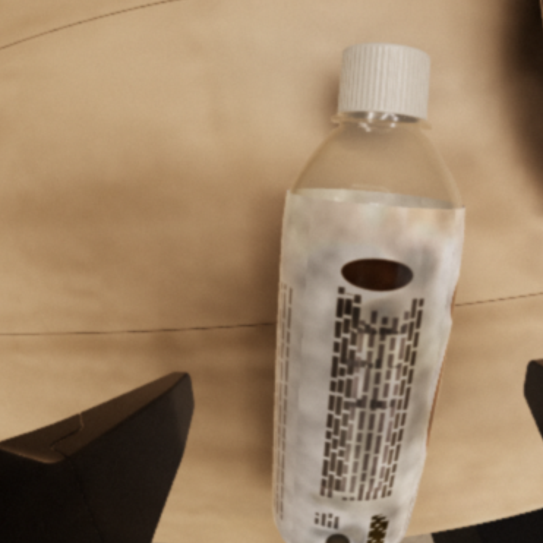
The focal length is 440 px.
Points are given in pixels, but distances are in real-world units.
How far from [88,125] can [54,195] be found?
0.04 metres

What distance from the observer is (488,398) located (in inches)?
7.91

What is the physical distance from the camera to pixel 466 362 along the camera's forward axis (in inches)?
7.76

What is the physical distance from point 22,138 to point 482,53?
0.22 m

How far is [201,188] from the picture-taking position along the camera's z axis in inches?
7.46

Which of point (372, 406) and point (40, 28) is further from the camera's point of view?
point (40, 28)

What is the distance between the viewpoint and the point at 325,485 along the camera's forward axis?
14.9cm

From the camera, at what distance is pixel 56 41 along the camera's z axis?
0.18m

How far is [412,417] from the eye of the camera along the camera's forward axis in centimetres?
14.2

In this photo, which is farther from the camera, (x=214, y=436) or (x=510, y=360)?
(x=214, y=436)

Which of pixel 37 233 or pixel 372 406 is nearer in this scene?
pixel 372 406

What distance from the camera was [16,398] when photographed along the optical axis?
231 millimetres

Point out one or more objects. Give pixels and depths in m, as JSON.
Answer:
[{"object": "white bottle", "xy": [344, 388], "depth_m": 0.137}]

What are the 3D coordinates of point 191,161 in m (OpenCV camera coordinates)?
(-0.036, -0.047, 0.187)

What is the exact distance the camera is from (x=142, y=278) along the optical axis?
0.665ft

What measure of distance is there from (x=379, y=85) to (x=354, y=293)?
6.6 cm

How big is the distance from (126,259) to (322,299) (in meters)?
0.11

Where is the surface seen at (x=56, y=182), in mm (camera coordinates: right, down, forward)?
(-105, -41, 196)
